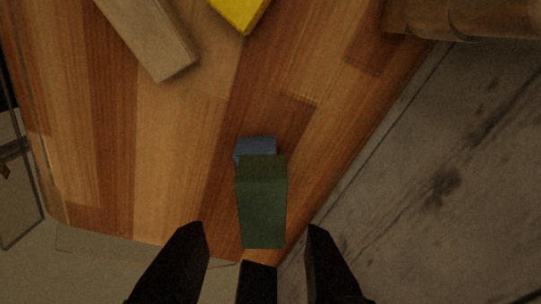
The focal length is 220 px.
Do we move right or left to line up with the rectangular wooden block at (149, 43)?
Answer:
Left.
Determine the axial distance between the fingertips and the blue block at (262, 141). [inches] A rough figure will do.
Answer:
3 in.
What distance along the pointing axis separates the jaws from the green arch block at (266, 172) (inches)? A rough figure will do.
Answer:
1 in.
